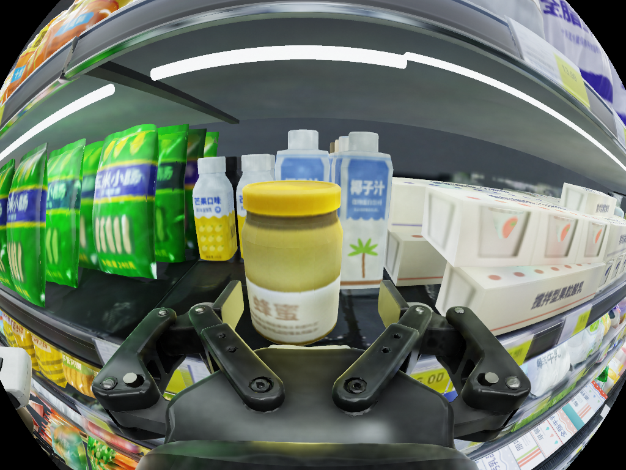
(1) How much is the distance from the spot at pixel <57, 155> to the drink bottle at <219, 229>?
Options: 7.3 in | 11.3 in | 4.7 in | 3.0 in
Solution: 11.3 in
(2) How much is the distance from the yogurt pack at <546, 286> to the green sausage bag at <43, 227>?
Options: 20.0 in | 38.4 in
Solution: 20.0 in
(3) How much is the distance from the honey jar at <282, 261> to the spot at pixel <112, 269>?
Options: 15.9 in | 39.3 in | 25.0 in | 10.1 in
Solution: 10.1 in
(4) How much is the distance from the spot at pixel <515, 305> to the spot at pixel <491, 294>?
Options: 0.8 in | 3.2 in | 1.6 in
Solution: 1.6 in
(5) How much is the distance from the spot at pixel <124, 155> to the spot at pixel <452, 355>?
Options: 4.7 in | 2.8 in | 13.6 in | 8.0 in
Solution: 13.6 in
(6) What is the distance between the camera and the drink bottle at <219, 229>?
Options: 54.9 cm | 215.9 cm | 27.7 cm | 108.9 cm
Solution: 27.7 cm
